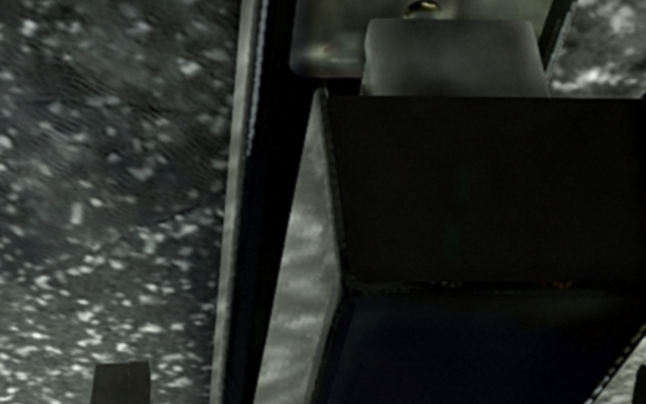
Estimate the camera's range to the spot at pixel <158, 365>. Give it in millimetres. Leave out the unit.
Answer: 215
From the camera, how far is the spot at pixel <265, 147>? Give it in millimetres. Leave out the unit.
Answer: 150
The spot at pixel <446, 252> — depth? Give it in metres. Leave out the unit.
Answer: 0.10
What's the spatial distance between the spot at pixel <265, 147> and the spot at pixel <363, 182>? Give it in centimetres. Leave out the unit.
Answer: 5
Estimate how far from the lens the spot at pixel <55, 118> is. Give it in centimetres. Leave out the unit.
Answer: 16
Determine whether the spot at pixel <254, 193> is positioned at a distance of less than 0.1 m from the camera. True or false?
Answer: false
